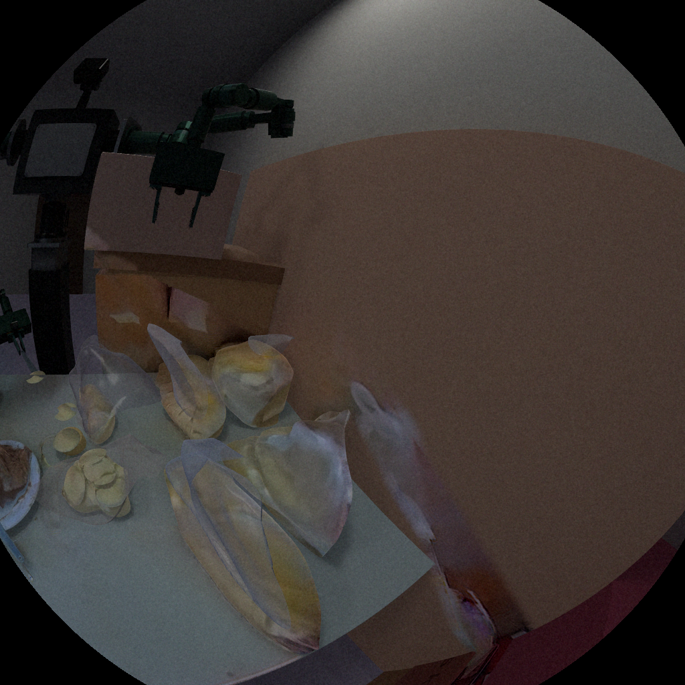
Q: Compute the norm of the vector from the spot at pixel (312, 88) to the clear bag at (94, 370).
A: Around 49.8in.
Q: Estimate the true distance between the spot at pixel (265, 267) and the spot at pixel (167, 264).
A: Around 11.4in.
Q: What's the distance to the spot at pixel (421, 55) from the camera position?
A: Around 15.7in.
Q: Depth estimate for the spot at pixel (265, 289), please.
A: Around 32.2in.
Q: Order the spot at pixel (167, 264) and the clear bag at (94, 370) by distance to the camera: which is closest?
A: The clear bag at (94, 370).
